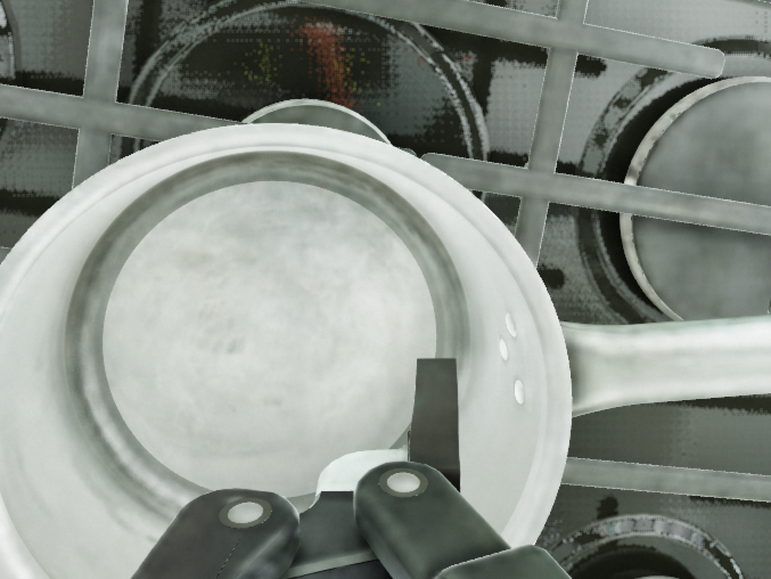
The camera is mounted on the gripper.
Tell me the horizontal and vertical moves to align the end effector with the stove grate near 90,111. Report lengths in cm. left: 14.1, up: 2.6
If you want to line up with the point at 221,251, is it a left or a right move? left
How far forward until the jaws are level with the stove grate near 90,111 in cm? 14.7
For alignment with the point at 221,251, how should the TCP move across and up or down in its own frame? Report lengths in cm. left: 10.2, down: 1.8
